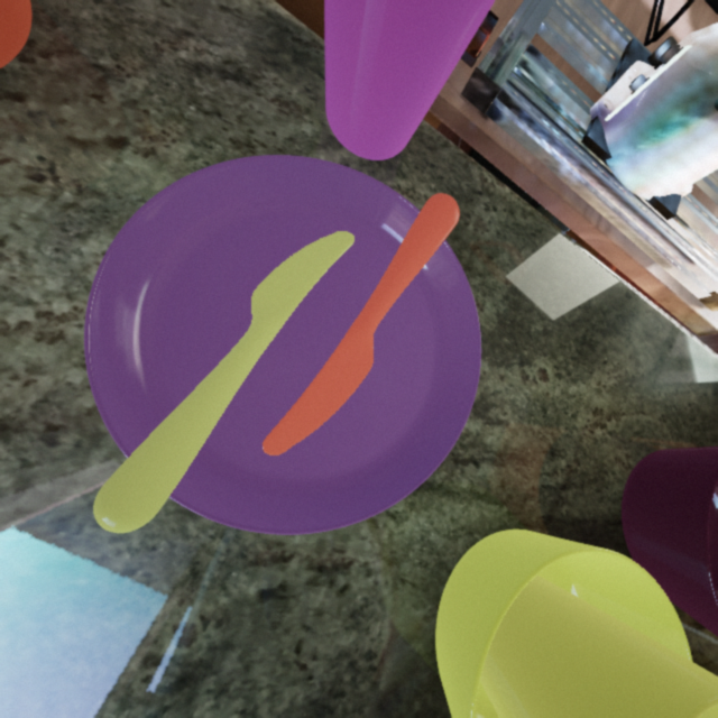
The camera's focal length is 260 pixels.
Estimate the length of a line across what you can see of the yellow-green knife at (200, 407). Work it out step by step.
Physical span ≈ 16.6 cm
Edge pixels: (105, 530), (338, 231)
Span in the image = √((338 − 105)² + (530 − 231)²) = 379 px
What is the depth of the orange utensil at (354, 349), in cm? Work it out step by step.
Physical span ≈ 16.5 cm
Edge pixels: (285, 452), (456, 201)
Span in the image = √((456 − 285)² + (452 − 201)²) = 304 px
Distance from the camera = focal length × physical span / span in the image = 260 × 16.5 / 304 = 14.1 cm
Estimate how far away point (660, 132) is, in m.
0.310
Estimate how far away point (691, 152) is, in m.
0.307
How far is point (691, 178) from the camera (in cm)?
34.3
